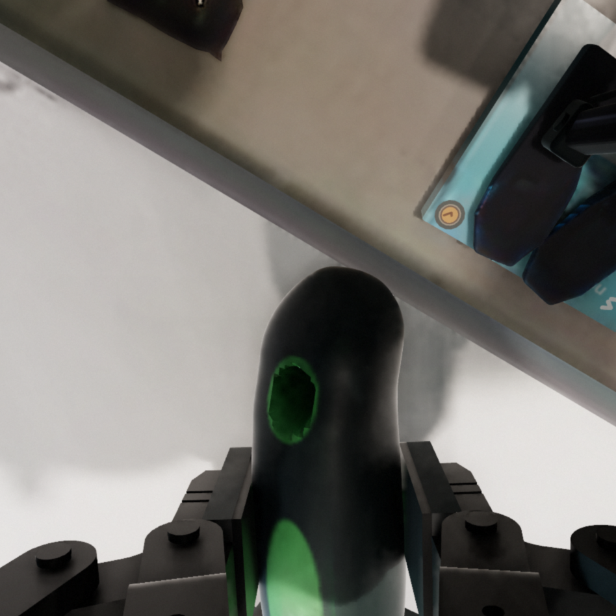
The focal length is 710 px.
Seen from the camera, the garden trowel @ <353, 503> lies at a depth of 0.124 m.
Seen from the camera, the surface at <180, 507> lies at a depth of 0.132 m.
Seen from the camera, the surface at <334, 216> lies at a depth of 0.937 m.
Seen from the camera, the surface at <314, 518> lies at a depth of 0.124 m.
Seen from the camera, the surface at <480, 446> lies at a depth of 0.176 m.
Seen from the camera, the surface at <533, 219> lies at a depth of 0.838 m.
